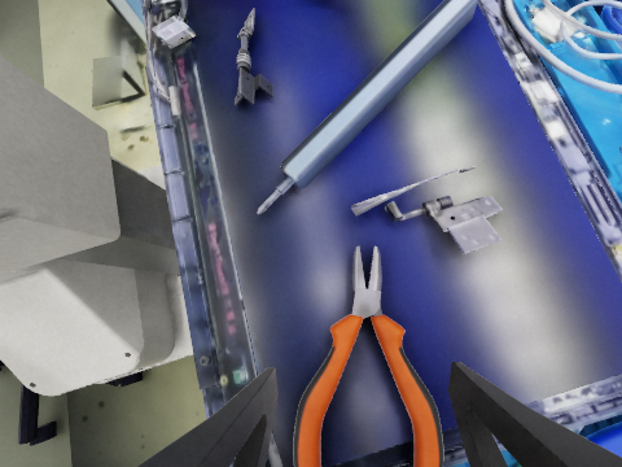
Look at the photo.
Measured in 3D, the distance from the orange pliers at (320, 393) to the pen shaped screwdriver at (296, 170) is 119mm.
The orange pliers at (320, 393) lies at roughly 138mm from the camera.
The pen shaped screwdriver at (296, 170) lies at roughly 165mm from the camera.
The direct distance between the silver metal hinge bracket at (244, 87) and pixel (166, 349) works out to 657mm.
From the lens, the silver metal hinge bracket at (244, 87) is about 182mm away.
